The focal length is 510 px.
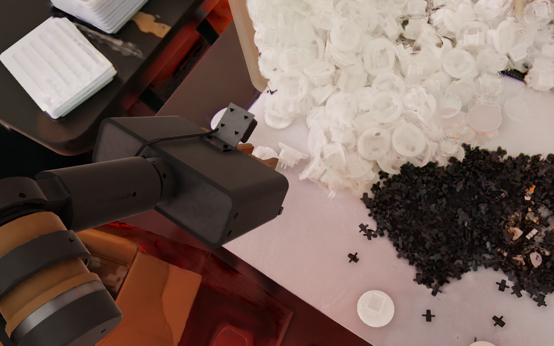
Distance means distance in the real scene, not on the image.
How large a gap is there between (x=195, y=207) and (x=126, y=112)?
0.96 metres

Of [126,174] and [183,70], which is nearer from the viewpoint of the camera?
[126,174]

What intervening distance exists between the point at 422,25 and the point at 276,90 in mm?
172

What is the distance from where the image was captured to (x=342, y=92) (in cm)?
51.9

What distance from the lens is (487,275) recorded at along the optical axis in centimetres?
45.9

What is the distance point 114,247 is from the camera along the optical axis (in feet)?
2.56

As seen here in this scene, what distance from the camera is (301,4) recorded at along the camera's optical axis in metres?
0.58

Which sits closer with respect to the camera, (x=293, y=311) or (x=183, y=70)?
(x=183, y=70)

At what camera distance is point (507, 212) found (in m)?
0.47

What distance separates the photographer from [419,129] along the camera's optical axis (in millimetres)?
497

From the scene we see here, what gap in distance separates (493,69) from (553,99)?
67 millimetres

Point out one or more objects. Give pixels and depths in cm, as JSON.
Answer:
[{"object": "white plastic disc cap", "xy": [314, 172], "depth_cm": 51.3}]

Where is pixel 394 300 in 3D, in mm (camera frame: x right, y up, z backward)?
(106, -116, -463)

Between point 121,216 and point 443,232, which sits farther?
point 443,232

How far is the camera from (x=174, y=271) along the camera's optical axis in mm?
717

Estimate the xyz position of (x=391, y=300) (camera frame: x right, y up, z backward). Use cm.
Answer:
(10.3, -11.5, -46.1)

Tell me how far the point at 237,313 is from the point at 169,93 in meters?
0.45

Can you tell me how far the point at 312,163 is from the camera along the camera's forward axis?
505mm
